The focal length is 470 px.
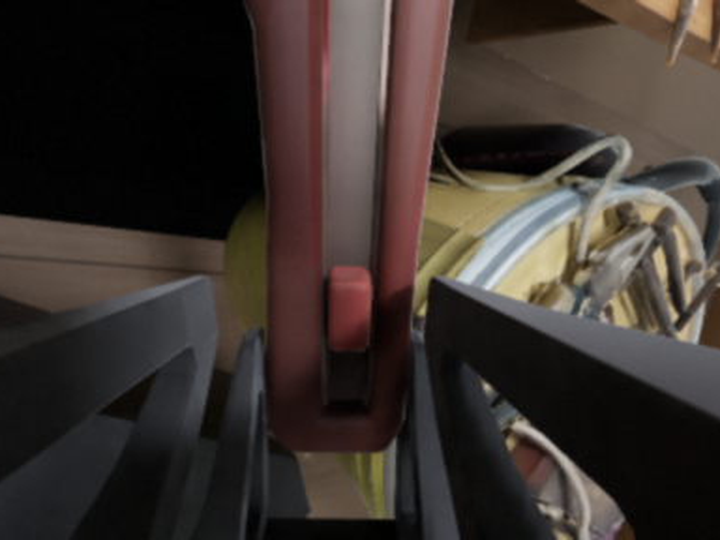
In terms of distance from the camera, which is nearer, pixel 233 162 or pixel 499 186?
pixel 499 186

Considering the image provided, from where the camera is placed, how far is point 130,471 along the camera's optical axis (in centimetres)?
6.6

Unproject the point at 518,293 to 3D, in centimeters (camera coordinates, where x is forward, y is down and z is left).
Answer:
(34.0, 1.7, -11.2)

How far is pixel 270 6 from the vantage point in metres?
0.072

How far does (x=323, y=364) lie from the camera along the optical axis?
0.110 metres

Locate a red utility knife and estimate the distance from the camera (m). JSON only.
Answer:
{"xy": [349, 59], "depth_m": 0.082}

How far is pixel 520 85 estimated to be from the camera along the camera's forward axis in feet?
2.972

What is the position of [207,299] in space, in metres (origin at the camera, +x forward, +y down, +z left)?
(0.084, 0.005, 0.028)

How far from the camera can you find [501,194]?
390 millimetres

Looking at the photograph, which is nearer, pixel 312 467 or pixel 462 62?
pixel 462 62

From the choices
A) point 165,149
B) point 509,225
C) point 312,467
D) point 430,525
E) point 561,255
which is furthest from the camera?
point 312,467

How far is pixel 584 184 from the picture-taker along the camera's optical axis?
373mm

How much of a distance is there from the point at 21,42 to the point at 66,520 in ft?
1.605

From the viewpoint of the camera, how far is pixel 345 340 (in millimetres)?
101

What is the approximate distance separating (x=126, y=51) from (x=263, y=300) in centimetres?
33.8

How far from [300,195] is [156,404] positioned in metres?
0.043

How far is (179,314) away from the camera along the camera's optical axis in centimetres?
6.9

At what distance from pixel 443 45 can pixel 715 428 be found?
68 mm
